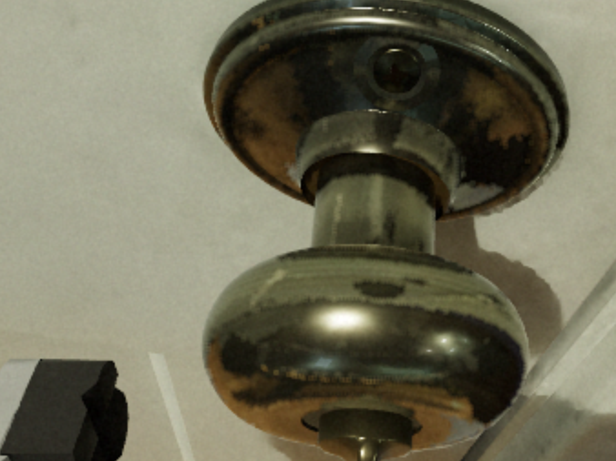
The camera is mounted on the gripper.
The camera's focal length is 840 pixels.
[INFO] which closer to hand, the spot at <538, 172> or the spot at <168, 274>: the spot at <538, 172>
